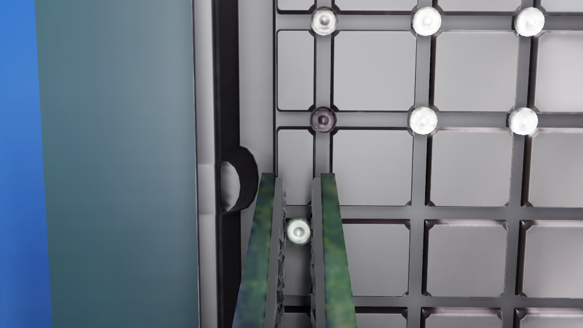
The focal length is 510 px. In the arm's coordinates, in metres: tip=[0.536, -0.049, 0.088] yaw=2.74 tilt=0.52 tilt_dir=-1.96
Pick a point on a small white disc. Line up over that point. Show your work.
Small white disc: pixel (529, 121)
Spot straight below the gripper: (299, 194)
Error right in the image ≈ 0.074 m
Error up in the image ≈ 0.024 m
Image right, in the arm's axes = (cos(yaw), sin(yaw)) = (cos(2.74), sin(2.74)) = (-0.920, 0.391)
Image up, in the arm's axes = (-sin(yaw), cos(yaw)) = (-0.391, -0.920)
Move = error right · image right + error up · image up = 0.074 · (-0.920, 0.391) + 0.024 · (-0.391, -0.920) = (-0.077, 0.007) m
Goal = tip + move = (0.536, -0.049) + (-0.077, 0.007) = (0.459, -0.042) m
Distance to move = √((-0.077)² + 0.007²) = 0.077 m
Lined up before moving (within 0.02 m)? 0.077 ≥ 0.02, so no
